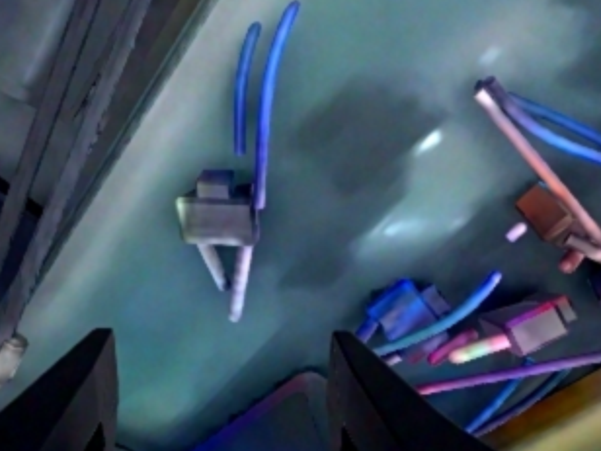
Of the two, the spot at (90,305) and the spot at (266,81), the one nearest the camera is the spot at (266,81).
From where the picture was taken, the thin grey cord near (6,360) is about 6 in away.
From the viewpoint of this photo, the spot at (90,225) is 7 in away.
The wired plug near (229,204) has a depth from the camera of 6 in.
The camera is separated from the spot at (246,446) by 8 in.
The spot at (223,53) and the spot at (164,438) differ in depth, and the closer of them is the spot at (223,53).
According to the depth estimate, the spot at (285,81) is 6 in from the camera.
